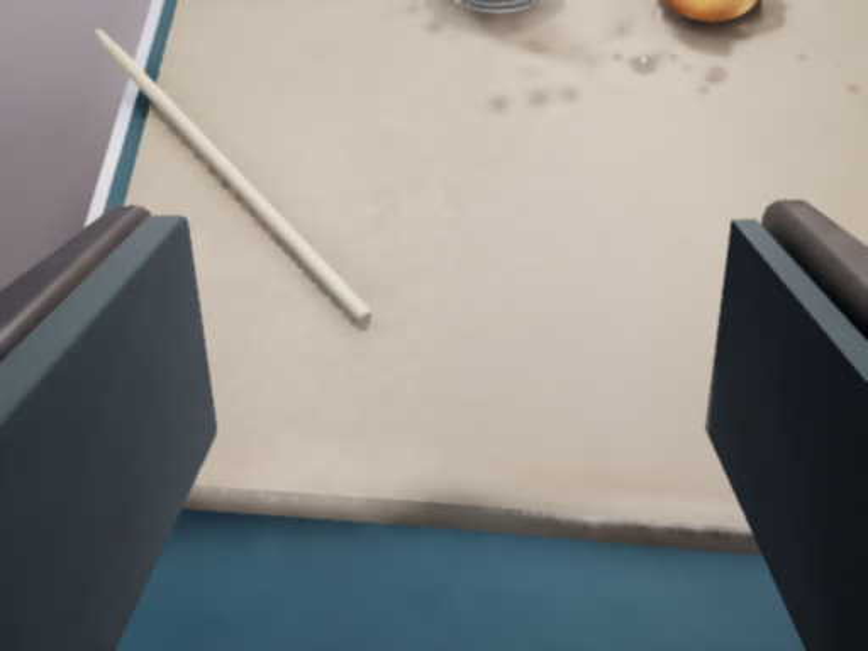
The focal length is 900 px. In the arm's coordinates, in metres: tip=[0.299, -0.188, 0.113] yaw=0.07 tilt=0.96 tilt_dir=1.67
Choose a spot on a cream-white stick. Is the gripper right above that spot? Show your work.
Cream-white stick: at (112, 48)
Going straight down, the gripper lands at: (495, 642)
Error right in the picture ≈ -0.123 m
Error up in the picture ≈ 0.190 m
Picture right, in the arm's axes = (cos(yaw), sin(yaw)) = (cos(0.07), sin(0.07)) = (0.998, 0.070)
Picture up, in the arm's axes = (-sin(yaw), cos(yaw)) = (-0.070, 0.998)
Move = error right * picture right + error up * picture up = -0.123 * (0.998, 0.070) + 0.190 * (-0.070, 0.998) = (-0.136, 0.181) m
New position = tip + move = (0.299, -0.188) + (-0.136, 0.181) = (0.163, -0.007) m
Distance to move = sqrt((-0.136)^2 + 0.181^2) = 0.226 m
Lined up (within 0.02 m)? 0.226 >= 0.02, so no
